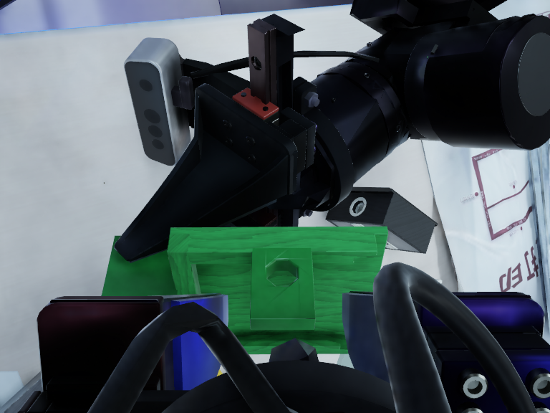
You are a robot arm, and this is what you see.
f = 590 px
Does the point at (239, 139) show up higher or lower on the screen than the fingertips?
higher

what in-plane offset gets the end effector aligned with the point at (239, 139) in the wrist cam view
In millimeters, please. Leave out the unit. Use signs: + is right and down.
[-19, -50]

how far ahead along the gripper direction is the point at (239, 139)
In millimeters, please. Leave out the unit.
69

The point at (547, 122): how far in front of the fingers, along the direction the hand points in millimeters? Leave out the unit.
93

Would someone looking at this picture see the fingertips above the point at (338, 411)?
yes

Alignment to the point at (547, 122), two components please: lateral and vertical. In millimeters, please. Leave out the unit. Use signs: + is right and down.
[+127, -56]

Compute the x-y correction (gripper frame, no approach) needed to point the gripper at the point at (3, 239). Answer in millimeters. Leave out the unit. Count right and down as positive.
[-171, +20]

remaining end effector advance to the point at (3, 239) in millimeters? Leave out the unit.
160

